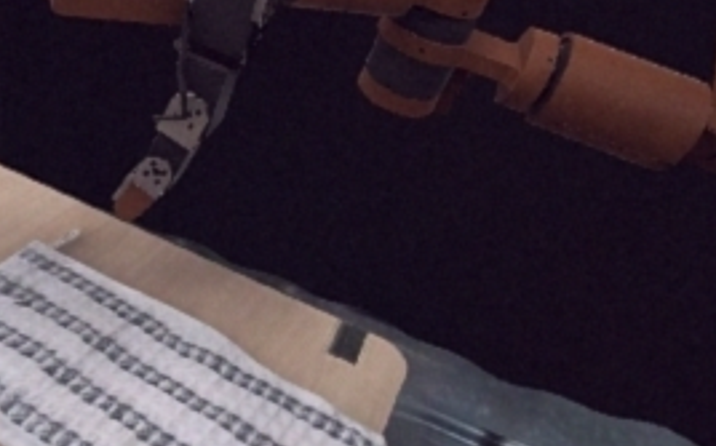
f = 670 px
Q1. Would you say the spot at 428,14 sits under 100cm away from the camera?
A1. yes

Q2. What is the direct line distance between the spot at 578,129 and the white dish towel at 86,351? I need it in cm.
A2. approximately 38.5cm

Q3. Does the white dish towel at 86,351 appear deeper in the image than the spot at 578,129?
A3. no

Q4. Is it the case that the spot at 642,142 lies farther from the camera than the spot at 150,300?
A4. yes

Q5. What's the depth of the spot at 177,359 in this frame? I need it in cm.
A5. approximately 41.0cm

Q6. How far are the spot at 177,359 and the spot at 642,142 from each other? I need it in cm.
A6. approximately 36.8cm

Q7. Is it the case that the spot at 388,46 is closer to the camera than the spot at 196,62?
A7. no

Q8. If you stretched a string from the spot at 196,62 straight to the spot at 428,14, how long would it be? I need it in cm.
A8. approximately 20.9cm

